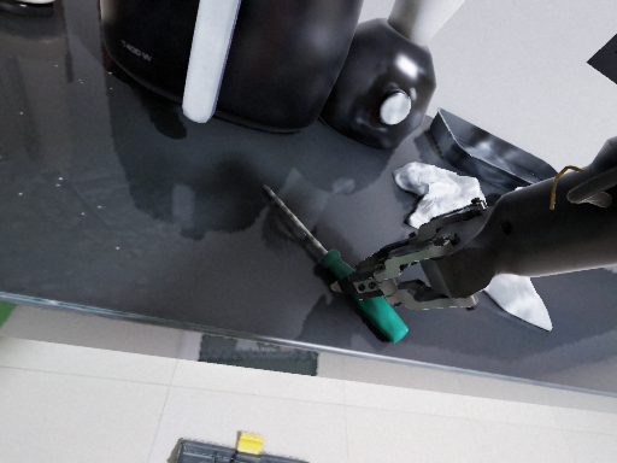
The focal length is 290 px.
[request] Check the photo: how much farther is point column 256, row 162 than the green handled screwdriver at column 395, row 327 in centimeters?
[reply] 8.8 cm
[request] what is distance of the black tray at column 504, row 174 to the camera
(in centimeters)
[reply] 57.0 cm
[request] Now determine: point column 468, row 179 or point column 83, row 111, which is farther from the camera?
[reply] point column 468, row 179
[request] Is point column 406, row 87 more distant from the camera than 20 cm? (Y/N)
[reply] Y
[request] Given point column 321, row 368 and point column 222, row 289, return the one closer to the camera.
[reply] point column 222, row 289
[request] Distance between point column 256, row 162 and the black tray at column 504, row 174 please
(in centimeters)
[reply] 50.3 cm
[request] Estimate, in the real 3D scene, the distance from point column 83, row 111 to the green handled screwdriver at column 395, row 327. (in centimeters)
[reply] 34.3 cm
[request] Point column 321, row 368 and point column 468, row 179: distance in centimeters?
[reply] 41.4 cm
